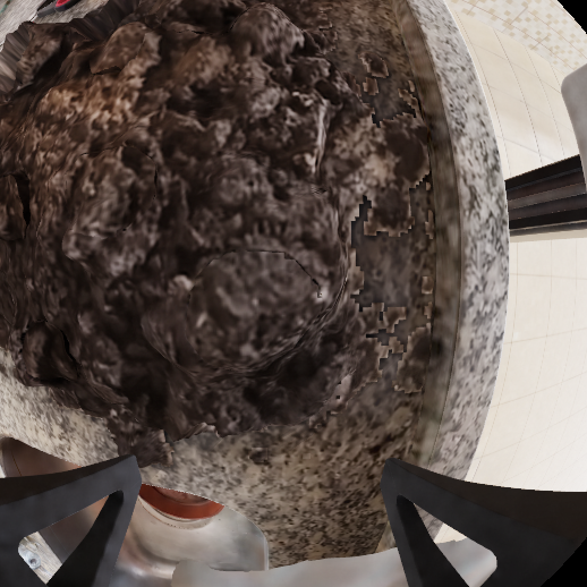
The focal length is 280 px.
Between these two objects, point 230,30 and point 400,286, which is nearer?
point 230,30

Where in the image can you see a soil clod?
(229, 294)

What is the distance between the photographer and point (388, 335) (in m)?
0.136

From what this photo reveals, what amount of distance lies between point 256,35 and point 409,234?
0.118 metres

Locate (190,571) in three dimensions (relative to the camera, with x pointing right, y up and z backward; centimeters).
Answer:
(-4.0, -12.0, -7.1)

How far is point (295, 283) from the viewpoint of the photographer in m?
0.091

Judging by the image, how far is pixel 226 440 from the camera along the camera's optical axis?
0.446 ft

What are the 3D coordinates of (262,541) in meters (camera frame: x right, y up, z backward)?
(-0.038, -0.388, -0.314)

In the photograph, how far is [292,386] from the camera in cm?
12.5

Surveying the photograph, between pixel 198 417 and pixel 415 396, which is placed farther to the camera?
pixel 415 396

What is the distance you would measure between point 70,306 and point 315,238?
107mm

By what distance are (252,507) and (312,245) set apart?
0.539ft

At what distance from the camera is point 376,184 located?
0.127 m

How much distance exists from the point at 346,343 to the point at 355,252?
0.143 ft

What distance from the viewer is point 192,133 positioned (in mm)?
92

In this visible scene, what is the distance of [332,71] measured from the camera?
10.5 centimetres

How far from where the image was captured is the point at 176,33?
0.073 m
